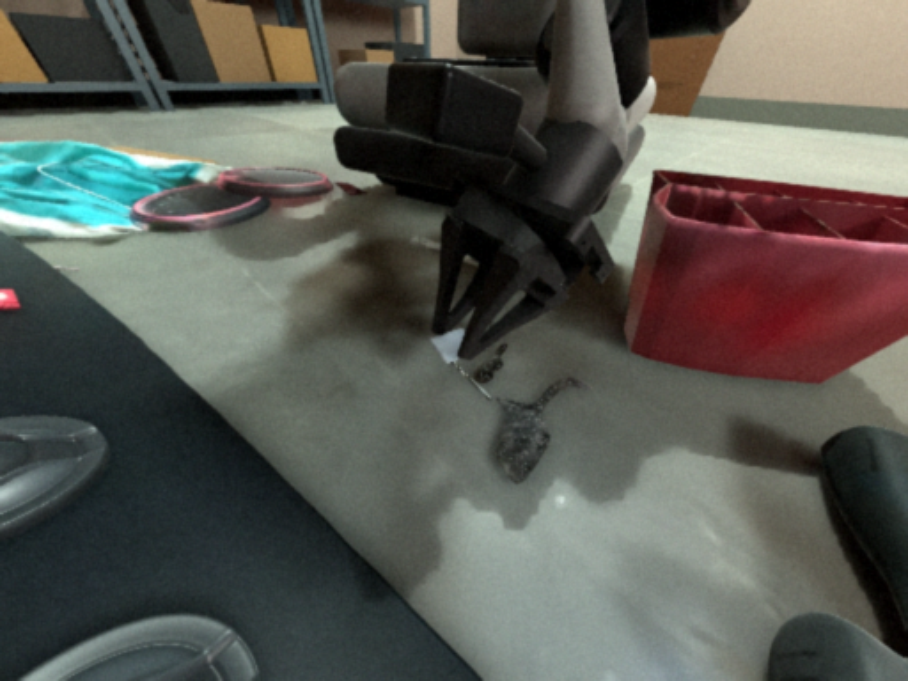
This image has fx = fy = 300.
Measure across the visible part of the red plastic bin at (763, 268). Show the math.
Actual size ≈ 17.7 cm
Edges: (760, 377), (782, 183)
Size in the image = √((782 - 760)² + (377 - 183)²) = 195 px
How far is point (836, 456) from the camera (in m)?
0.194
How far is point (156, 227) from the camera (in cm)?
46.1
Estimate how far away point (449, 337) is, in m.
0.225
